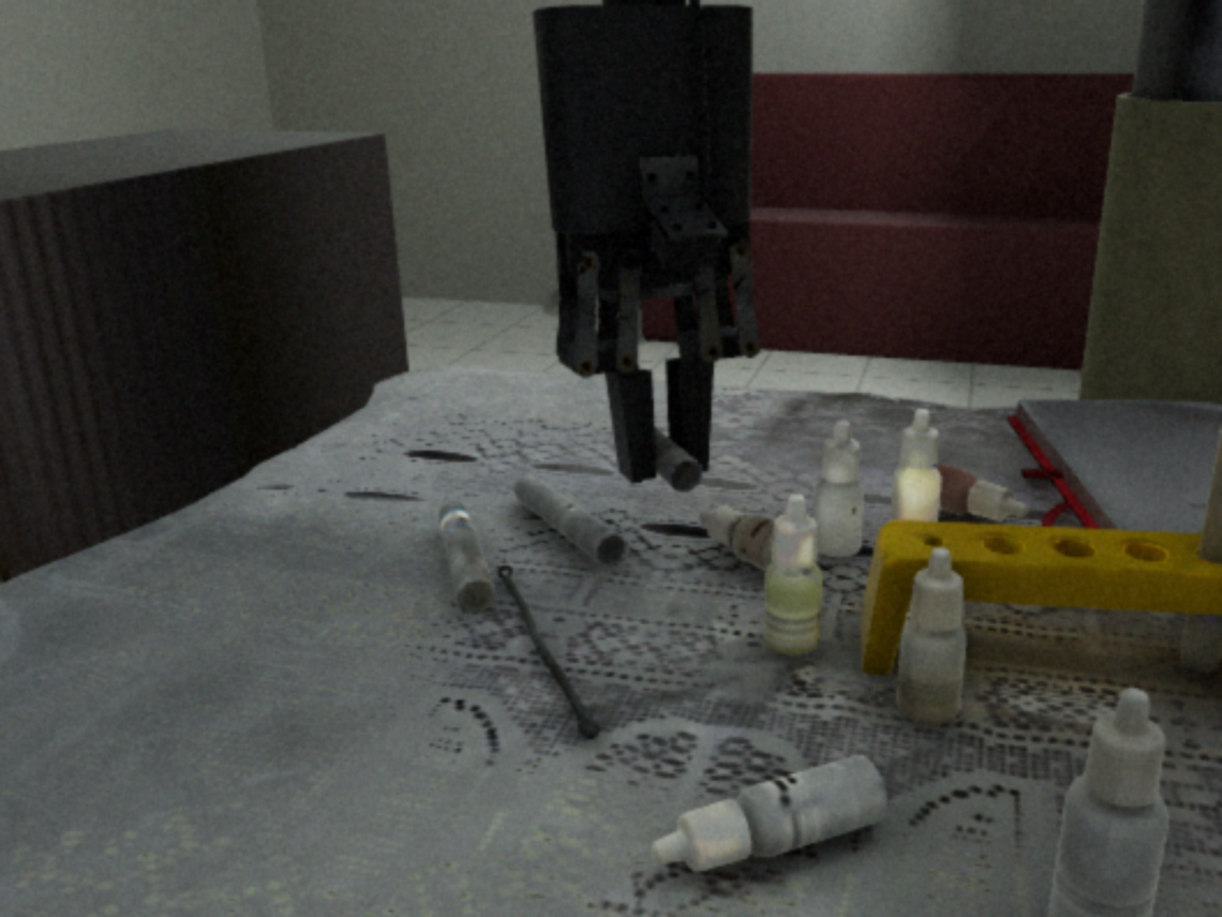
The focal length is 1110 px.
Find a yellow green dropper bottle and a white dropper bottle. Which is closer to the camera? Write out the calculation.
Yellow green dropper bottle: pixel (798, 608), depth ≈ 45.0 cm
White dropper bottle: pixel (777, 832), depth ≈ 33.7 cm
Compare the depths: 33.7 < 45.0
Closer: white dropper bottle
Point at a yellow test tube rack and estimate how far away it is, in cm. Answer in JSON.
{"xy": [1133, 578], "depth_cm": 42.0}
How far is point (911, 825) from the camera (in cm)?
36.2
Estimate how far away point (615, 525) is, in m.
0.581
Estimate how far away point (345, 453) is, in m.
0.681
